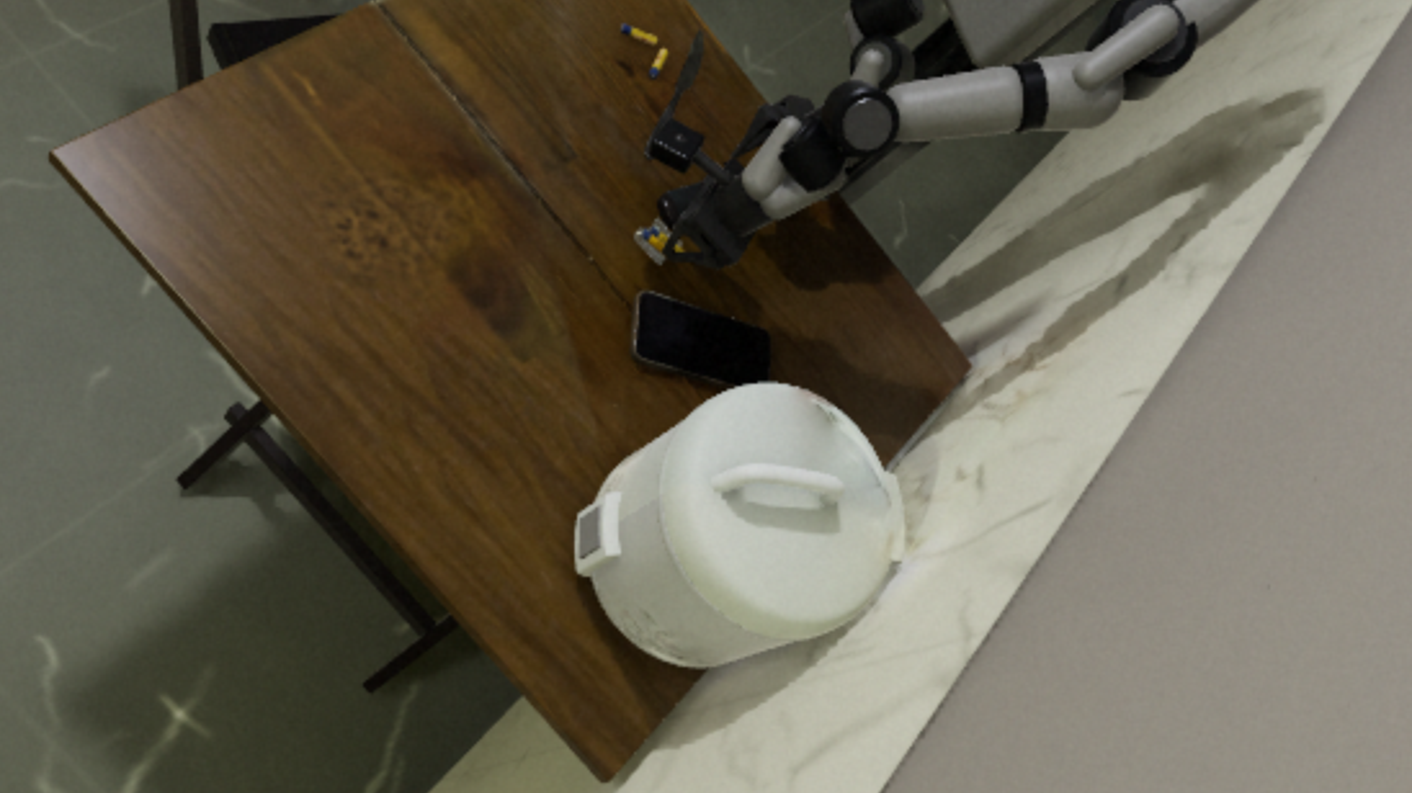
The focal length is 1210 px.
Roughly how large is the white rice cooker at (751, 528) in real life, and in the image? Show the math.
Actual span: about 28.7 cm
Endpoints: (615, 625), (870, 445)
Span in the image = sqrt((870 - 615)^2 + (625 - 445)^2) = 312 px
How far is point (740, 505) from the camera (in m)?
0.99
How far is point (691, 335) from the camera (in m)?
1.30
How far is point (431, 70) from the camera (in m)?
1.24
